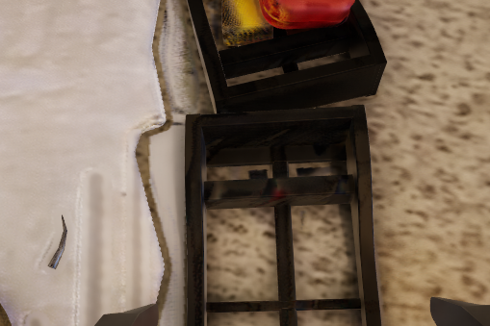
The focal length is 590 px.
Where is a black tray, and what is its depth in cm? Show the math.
Pixel: (319, 132)
Endpoints: (186, 235), (373, 232)
Span in pixels = sqrt((373 - 186)^2 + (235 - 232)^2) = 187 px
Physical span: about 8.6 cm
Distance from the camera = focal length * physical span / span in pixels = 590 * 8.6 / 187 = 27.1 cm
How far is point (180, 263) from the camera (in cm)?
29.0
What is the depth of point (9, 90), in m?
0.327
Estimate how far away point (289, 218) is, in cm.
28.9
